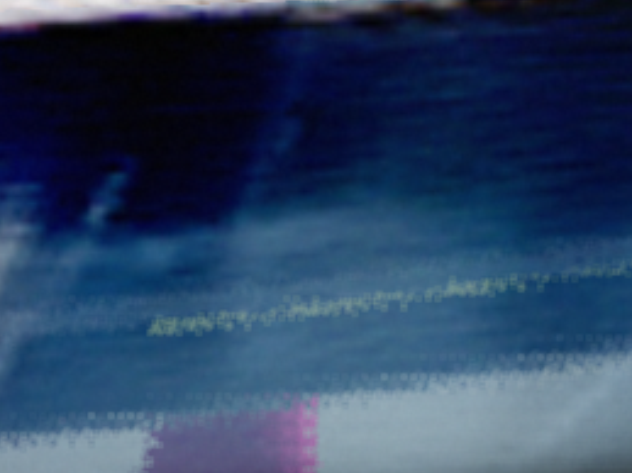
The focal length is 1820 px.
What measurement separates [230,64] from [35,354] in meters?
0.027

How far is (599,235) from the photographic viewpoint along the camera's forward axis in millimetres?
138

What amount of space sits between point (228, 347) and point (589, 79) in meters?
0.035

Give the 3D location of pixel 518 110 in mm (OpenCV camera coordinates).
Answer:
(16, -10, 141)

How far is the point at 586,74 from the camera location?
14.1 centimetres

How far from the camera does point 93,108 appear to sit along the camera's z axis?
0.465 feet

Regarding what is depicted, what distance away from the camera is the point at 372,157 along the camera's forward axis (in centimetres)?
14.0

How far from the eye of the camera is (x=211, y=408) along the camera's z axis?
13.6 centimetres

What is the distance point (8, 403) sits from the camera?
0.450 feet

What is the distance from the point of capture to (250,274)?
0.139 m

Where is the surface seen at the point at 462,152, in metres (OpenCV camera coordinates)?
(0.011, -0.006, 0.140)

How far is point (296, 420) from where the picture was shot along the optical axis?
0.136m

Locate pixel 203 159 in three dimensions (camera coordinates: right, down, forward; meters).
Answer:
(-0.009, -0.006, 0.141)

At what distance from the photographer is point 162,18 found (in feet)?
0.469
